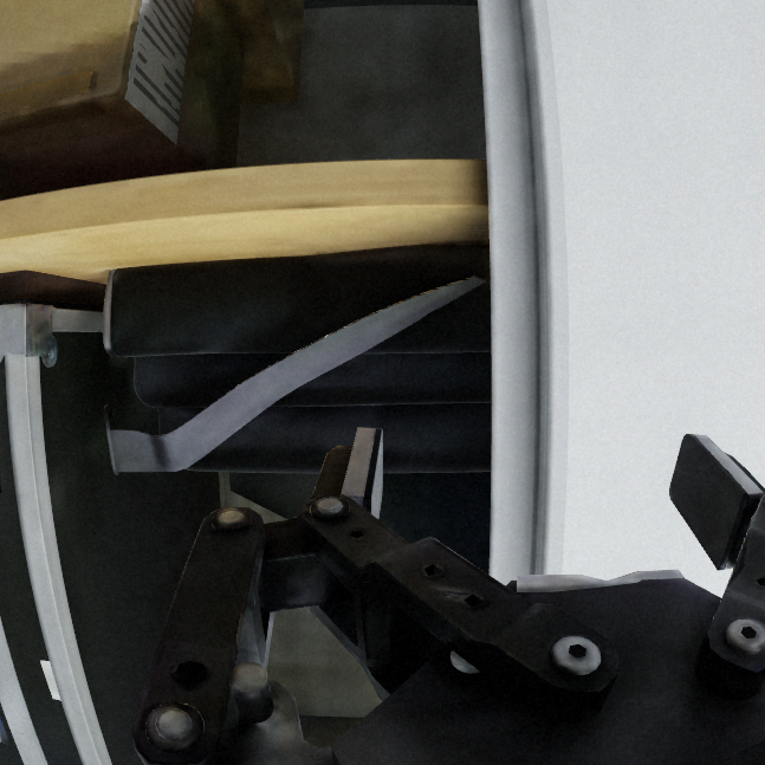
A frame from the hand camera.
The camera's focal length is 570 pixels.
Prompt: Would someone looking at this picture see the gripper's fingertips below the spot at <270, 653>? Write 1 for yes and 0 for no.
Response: 0.

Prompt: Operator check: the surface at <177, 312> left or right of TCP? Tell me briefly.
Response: Left, judging by the image.

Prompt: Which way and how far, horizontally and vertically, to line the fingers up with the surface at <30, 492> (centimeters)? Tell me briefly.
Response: About 32.5 centimetres left and 13.2 centimetres down.

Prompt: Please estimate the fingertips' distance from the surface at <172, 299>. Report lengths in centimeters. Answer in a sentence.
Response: It's 31.9 centimetres.

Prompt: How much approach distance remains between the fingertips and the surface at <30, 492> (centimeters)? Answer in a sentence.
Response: It's 15.2 centimetres.

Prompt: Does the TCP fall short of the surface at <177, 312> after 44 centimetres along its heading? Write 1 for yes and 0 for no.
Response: 0

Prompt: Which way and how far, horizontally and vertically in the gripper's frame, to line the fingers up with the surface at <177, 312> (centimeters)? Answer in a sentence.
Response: It's 21.0 centimetres left and 1.6 centimetres down in the gripper's frame.

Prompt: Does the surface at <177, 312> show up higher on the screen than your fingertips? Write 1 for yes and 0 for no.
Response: 1.

